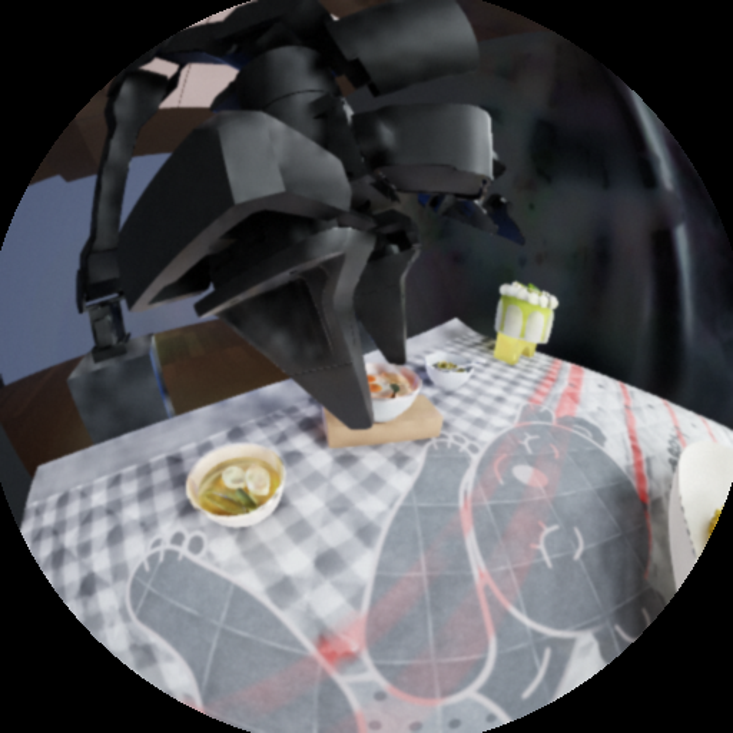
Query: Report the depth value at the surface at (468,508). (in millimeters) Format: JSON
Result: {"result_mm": 99}
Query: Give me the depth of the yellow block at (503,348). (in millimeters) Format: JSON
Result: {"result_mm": 260}
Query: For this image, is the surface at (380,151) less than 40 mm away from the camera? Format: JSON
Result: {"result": false}
